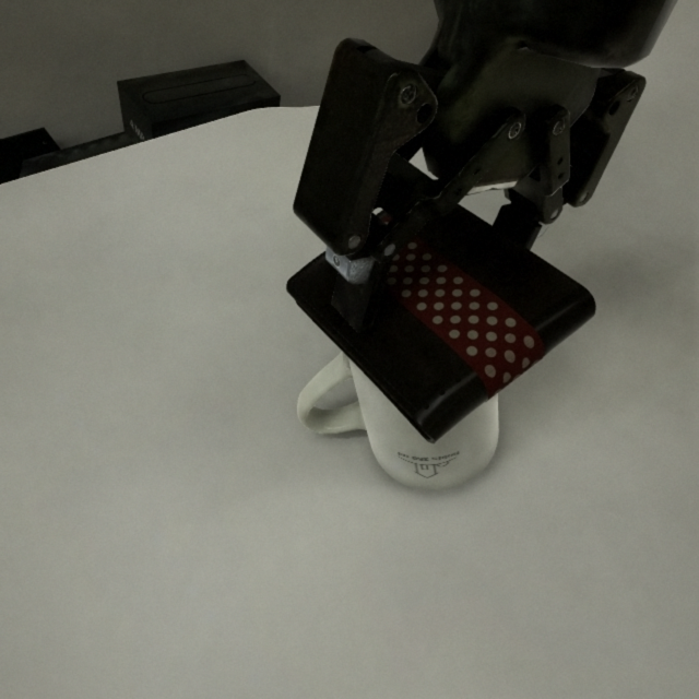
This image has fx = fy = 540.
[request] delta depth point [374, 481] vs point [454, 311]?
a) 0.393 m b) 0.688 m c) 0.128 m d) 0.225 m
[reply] c
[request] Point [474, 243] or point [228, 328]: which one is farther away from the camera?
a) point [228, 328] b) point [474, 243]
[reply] a
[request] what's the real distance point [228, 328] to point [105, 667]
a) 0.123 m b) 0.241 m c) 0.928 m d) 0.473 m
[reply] b
